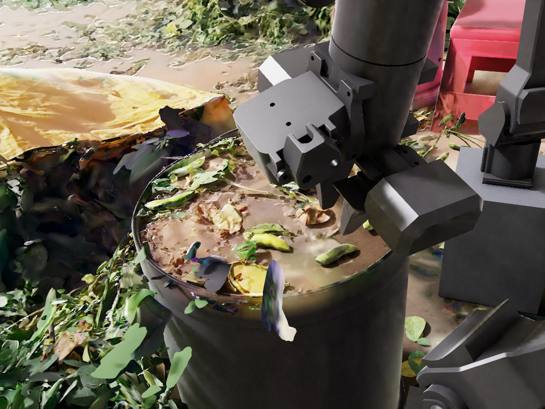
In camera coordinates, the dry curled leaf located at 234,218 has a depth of 518 millimeters.
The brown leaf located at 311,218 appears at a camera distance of 505 millimeters.
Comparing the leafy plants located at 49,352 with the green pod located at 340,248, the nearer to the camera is the green pod.
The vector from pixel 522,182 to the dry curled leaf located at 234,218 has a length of 439 millimeters.
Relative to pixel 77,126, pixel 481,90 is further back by 596 millimeters.
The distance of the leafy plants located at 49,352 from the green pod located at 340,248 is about 309 millimeters.
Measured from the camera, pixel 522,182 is 748 millimeters away.
